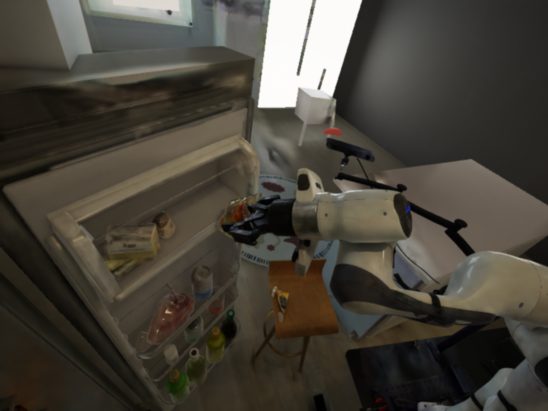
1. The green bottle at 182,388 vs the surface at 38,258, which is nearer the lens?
The surface at 38,258
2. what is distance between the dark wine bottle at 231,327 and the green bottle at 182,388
10.0 inches
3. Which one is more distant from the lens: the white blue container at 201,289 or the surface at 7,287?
The white blue container at 201,289
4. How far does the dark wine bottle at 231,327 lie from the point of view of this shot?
40.9 inches
